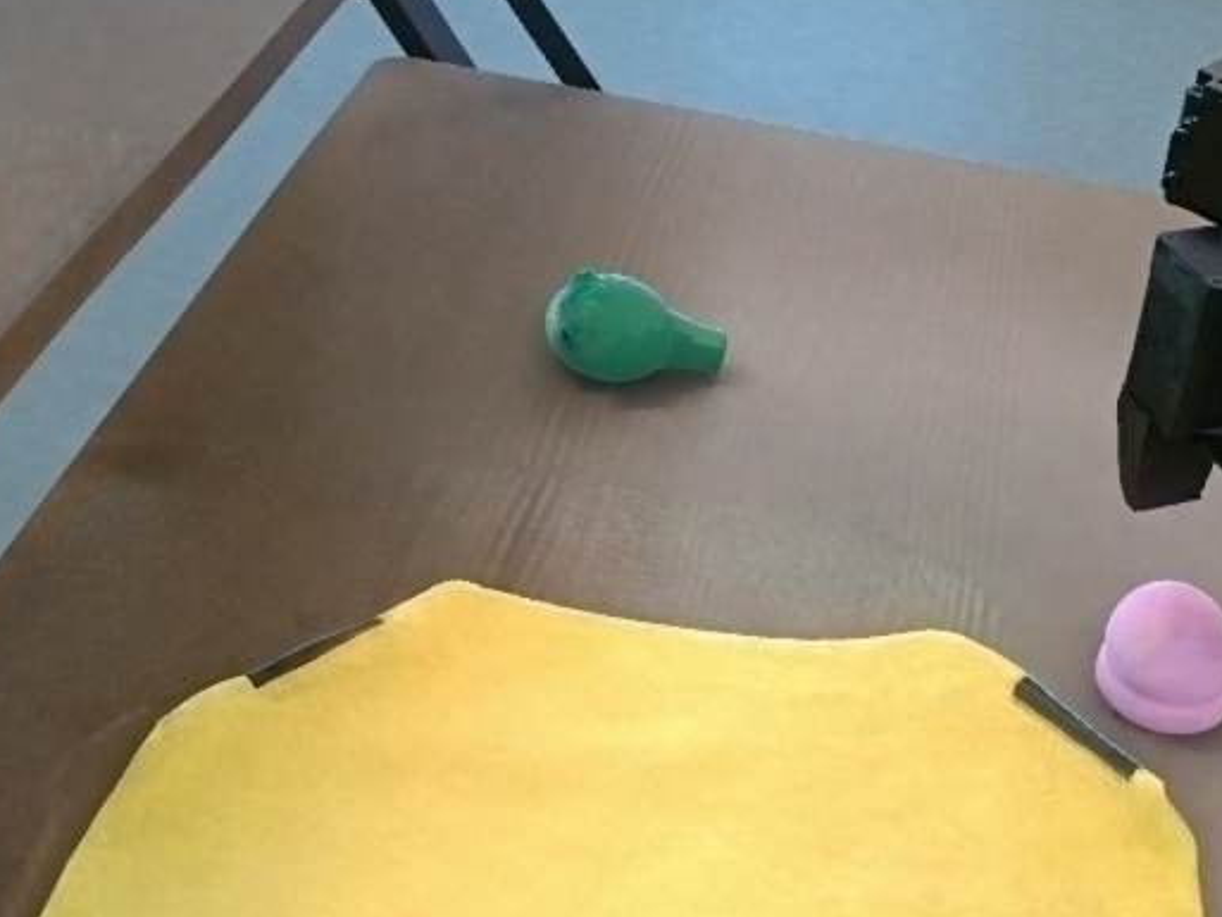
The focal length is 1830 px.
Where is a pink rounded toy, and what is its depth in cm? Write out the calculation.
Location: (1151, 680)
Edge pixels: (1166, 581), (1166, 733)
Size in pixels = 733 - 581 = 152 px
Actual size ≈ 4.6 cm
Distance = focal length × actual size / size in pixels = 1830 × 4.6 / 152 = 55.4 cm
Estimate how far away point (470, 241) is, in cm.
71.0
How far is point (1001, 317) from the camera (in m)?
0.724
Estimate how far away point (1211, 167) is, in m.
0.449
